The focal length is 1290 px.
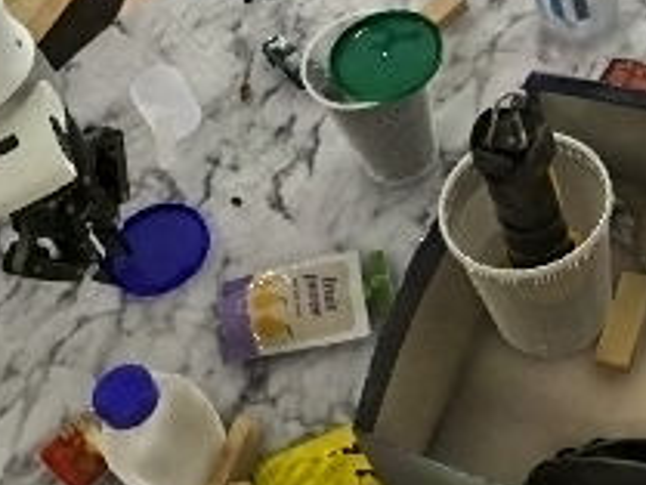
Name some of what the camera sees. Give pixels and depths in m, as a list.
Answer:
- white bottle (162, 464): 0.865 m
- cup (394, 152): 1.004 m
- green lid (406, 54): 0.952 m

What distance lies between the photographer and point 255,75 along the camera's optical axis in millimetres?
1164

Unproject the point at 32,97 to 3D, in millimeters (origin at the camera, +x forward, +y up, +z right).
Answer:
(834, 91, -180)

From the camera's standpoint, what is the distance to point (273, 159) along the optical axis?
110.2 centimetres

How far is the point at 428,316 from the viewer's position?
0.878m

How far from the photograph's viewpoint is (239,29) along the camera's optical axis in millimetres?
1203

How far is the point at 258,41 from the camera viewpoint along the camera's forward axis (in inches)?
46.73

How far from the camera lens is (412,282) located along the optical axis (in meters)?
0.856

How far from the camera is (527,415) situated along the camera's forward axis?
2.940 feet

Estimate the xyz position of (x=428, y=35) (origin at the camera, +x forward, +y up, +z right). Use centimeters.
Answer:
(95.9, 15.5, 7.9)

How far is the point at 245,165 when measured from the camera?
1.107m
